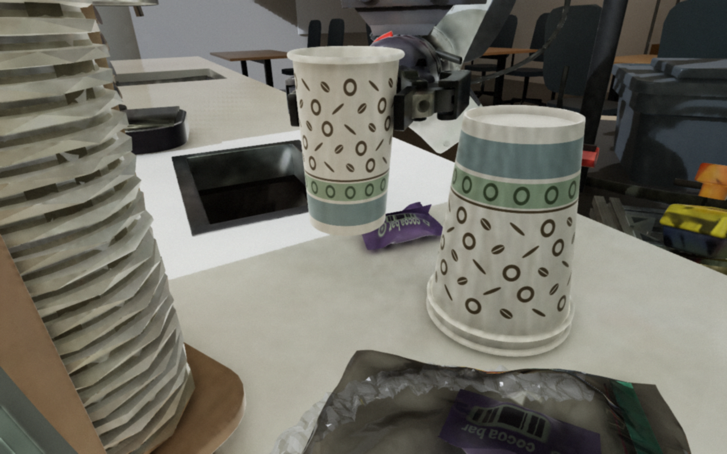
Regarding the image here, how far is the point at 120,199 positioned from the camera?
4.89 inches

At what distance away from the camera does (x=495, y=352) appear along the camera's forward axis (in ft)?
0.76

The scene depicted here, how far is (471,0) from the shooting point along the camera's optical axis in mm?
358

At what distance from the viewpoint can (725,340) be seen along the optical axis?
0.24m

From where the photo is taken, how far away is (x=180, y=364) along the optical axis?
6.57 inches

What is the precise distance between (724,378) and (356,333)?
0.20m

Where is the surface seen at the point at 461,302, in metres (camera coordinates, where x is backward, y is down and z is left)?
(-0.237, 0.043, -0.056)

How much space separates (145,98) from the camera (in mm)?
1163

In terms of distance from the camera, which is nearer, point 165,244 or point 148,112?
point 165,244

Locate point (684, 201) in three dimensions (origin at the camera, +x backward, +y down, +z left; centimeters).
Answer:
(-55.4, -3.3, -42.6)

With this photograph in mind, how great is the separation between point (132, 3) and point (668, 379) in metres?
0.73

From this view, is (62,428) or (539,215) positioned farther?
(539,215)

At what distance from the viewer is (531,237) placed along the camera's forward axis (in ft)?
0.69

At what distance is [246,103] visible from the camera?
1.05 m

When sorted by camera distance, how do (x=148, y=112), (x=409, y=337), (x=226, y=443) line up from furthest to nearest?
(x=148, y=112), (x=409, y=337), (x=226, y=443)

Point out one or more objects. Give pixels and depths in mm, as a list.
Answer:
- paper cup (342,79): 235 mm
- purple packet (400,226): 348 mm

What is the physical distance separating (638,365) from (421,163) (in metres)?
0.38

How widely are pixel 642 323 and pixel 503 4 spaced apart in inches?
12.91
